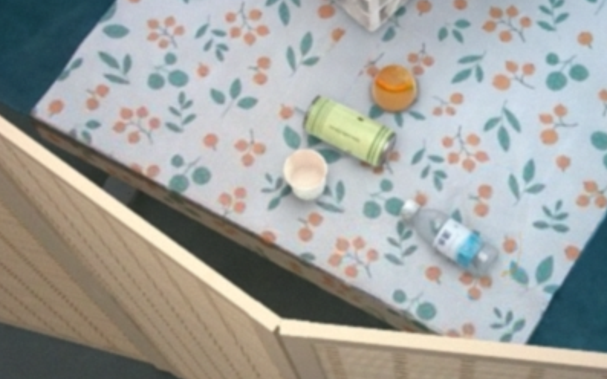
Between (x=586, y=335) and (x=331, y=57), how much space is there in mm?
629

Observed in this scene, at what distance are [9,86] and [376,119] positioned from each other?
0.634 m

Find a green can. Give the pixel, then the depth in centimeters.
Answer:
[341, 121], 242.3 centimeters

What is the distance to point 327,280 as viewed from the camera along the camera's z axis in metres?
2.439

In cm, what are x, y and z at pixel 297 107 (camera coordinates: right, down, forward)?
(-1.0, -13.7, 250.8)

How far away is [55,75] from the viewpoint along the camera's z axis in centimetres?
256.1

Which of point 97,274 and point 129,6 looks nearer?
point 97,274

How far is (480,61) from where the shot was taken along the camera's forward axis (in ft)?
8.234

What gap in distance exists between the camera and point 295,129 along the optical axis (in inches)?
98.26

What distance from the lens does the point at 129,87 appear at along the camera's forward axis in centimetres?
254.1

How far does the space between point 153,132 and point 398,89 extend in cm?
41.8

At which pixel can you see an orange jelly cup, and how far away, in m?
(393, 78), 2.448 m

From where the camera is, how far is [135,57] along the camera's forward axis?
2.558 metres

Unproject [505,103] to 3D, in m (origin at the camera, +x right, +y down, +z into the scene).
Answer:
(0.335, -0.143, 2.484)

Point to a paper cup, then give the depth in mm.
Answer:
[298, 167], 2458 mm

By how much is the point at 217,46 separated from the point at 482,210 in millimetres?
533

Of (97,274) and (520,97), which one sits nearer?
(97,274)

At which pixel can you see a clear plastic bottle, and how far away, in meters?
(428, 228), 2.372 meters

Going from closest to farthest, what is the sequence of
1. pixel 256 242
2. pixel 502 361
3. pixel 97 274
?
pixel 502 361 → pixel 97 274 → pixel 256 242

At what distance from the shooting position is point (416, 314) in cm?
238.0

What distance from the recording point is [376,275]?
240.4cm
